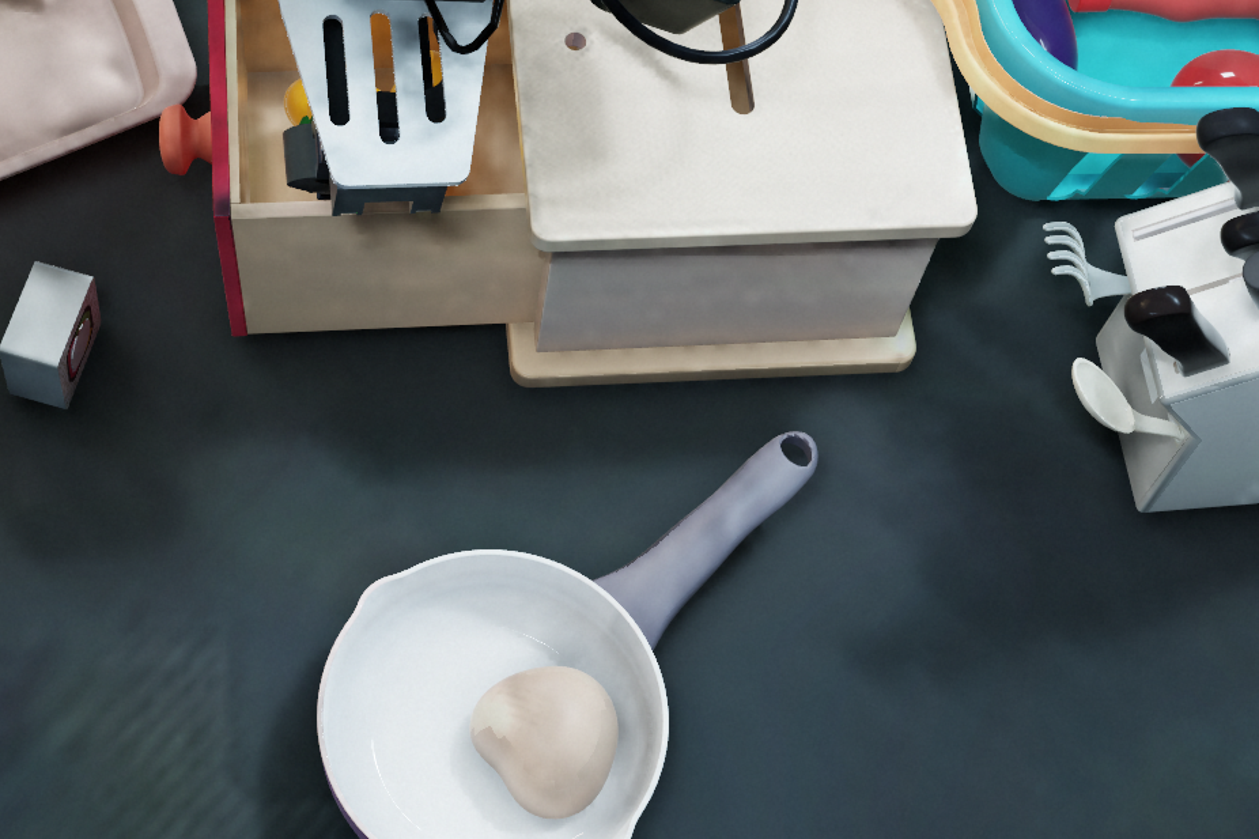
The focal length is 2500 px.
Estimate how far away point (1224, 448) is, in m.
0.848
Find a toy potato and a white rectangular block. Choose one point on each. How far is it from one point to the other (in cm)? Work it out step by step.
Toy potato: pixel (511, 725), depth ≈ 81.4 cm
White rectangular block: pixel (57, 298), depth ≈ 86.0 cm
Difference across the image ≈ 21.0 cm
Depth difference = 86.0 - 81.4 = 4.6 cm
Straight-line distance = √(difference across the image² + depth difference²) = √(21.0² + 4.6²) = 21.5 cm
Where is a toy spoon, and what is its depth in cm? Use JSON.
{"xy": [1116, 411], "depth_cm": 84.2}
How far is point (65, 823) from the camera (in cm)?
81.7
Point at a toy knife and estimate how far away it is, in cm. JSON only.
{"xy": [1197, 341], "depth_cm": 78.0}
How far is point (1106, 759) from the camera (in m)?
0.859
